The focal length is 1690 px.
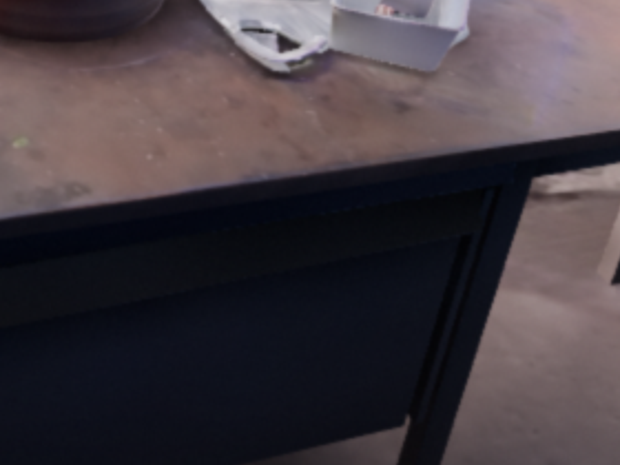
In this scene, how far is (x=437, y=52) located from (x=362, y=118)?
18.6 centimetres

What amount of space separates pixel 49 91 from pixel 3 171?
0.213 meters

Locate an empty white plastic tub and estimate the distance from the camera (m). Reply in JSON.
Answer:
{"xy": [362, 29], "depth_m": 2.622}

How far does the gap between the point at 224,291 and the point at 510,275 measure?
1.280 meters

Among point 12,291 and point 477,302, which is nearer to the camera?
point 12,291

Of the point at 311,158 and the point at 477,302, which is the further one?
the point at 477,302

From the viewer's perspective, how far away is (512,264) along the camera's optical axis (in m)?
3.744

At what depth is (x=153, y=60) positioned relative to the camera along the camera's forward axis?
2557 millimetres

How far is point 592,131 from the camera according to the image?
2628 mm

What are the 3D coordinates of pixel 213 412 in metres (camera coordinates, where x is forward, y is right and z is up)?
(2.730, -0.155, -0.289)

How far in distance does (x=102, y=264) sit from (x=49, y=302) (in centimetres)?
9.2

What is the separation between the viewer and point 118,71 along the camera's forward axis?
251.5 centimetres

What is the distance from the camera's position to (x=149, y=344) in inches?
100.64

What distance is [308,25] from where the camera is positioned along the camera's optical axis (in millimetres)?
2692

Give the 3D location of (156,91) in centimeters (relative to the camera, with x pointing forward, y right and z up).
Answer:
(249.1, -22.7, 20.8)

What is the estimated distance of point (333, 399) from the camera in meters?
2.856

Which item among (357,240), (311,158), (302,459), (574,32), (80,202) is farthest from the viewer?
(302,459)

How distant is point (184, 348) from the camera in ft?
8.531
